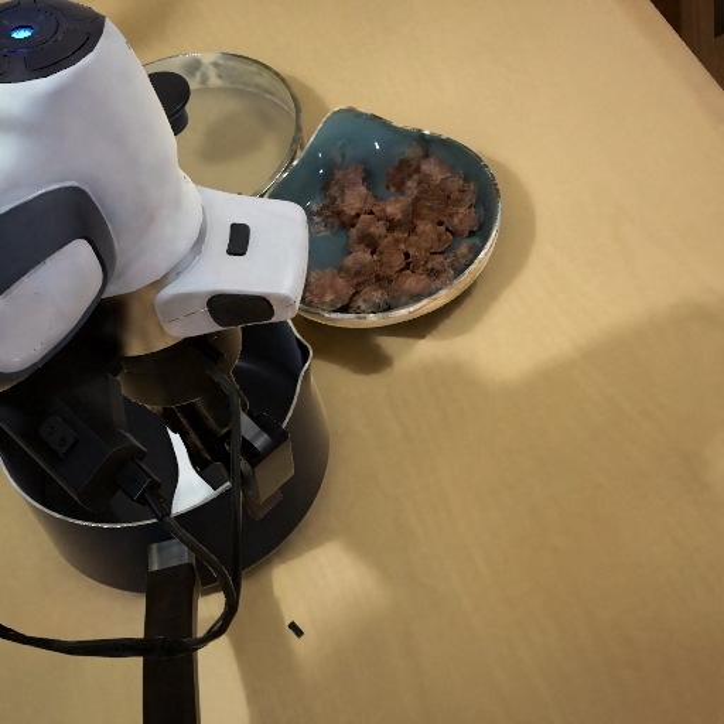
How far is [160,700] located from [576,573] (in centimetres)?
26.7

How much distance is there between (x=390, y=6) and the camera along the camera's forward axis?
1.381 meters

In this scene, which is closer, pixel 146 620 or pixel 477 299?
pixel 146 620

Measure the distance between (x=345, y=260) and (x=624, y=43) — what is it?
0.984 ft

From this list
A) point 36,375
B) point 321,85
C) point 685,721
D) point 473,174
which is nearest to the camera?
point 36,375

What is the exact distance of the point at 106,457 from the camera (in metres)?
0.788

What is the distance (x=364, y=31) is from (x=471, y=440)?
432mm

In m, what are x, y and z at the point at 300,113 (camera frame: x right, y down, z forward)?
(-0.047, -0.189, 1.269)

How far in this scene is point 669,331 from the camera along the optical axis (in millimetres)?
1111

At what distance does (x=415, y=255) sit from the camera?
1174mm

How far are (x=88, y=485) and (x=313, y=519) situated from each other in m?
0.307

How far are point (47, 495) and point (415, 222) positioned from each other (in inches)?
12.56

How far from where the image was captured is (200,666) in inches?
40.39

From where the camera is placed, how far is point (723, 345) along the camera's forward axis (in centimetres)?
109.5

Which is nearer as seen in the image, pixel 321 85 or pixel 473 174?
pixel 473 174

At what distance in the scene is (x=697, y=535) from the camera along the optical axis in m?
1.011

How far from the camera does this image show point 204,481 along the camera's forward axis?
43.37 inches

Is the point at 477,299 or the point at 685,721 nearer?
the point at 685,721

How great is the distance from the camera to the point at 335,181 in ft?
4.050

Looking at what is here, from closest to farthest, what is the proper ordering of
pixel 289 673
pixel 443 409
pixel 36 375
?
1. pixel 36 375
2. pixel 289 673
3. pixel 443 409

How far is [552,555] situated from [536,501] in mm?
41

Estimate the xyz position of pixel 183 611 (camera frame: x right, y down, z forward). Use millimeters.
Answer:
(-103, 144, 957)

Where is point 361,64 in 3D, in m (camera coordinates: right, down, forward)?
(-0.001, -0.241, 1.344)
